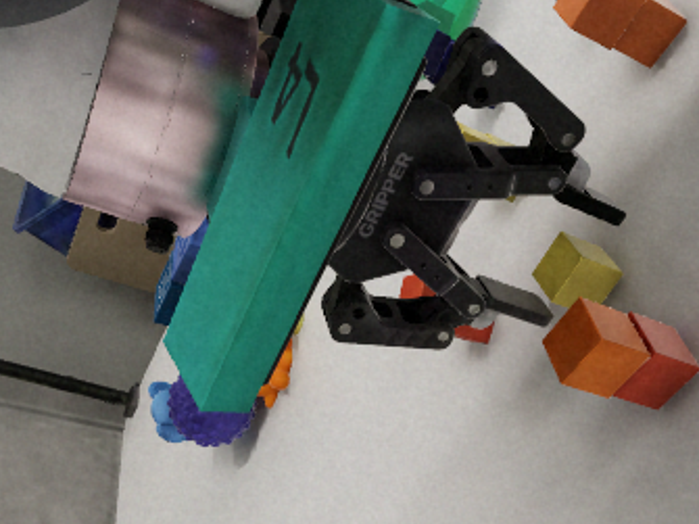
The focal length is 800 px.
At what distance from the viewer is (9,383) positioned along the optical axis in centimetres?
133.6

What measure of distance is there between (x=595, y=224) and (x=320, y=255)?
21.3 centimetres

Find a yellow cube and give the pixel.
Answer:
(572, 264)

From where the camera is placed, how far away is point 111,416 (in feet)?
4.54

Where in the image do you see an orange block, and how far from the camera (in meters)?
(649, 42), 0.398 meters

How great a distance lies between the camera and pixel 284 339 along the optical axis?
0.25 metres

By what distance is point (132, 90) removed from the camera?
259 mm

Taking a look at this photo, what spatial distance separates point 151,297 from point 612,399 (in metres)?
1.63

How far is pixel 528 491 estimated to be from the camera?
38.3cm

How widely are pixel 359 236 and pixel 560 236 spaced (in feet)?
0.35

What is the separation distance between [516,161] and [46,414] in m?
1.16

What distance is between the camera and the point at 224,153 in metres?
0.27

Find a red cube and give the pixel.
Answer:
(670, 353)

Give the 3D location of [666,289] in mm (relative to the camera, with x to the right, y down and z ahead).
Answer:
(137, 13, 349)

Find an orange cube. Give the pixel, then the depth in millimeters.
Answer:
(587,9), 383 millimeters

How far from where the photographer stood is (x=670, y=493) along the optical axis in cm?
30.8

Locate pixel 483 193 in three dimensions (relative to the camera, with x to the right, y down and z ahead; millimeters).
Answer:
(54, -26, 331)

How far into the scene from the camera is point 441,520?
1.443 ft
